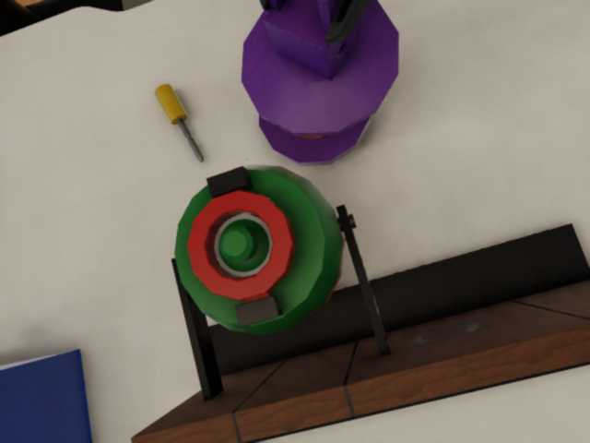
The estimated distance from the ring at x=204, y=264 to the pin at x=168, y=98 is 22 cm.
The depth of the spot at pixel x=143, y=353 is 40 cm.
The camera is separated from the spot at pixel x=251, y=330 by 27 cm.
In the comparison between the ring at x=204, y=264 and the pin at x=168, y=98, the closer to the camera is the ring.
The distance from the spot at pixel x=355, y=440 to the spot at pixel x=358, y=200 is 21 cm.
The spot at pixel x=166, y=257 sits 41 cm from the camera.
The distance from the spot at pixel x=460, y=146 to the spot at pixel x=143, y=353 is 35 cm.
